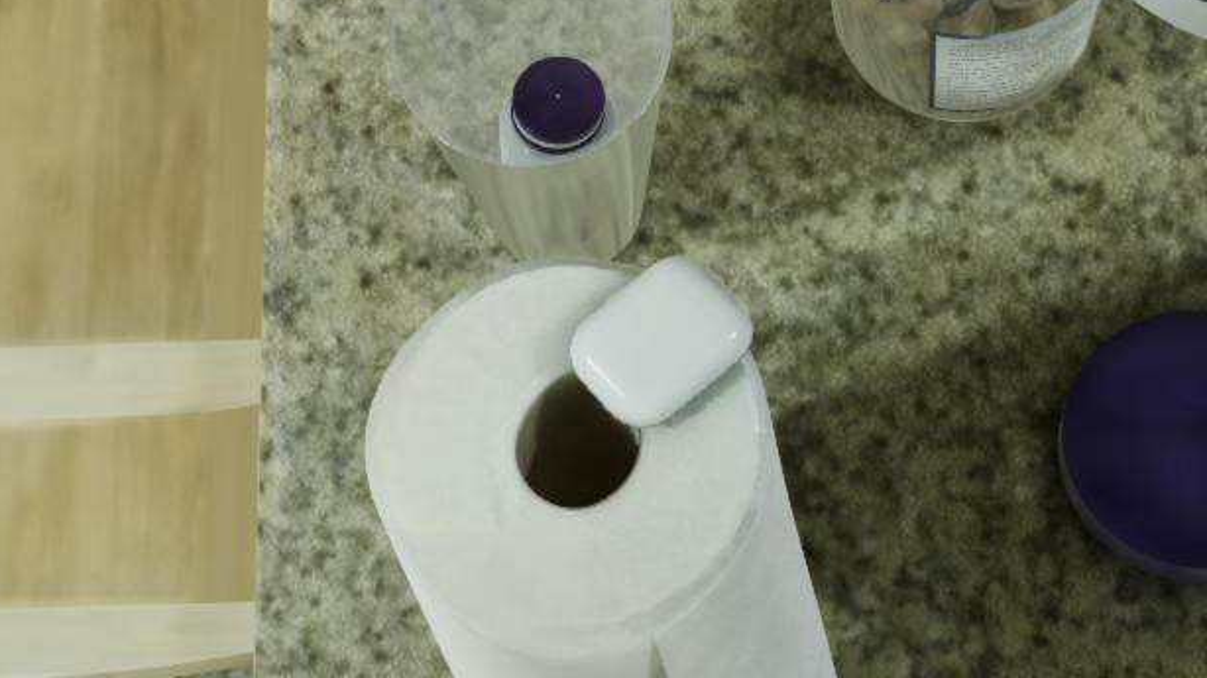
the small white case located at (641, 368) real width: 6.0cm
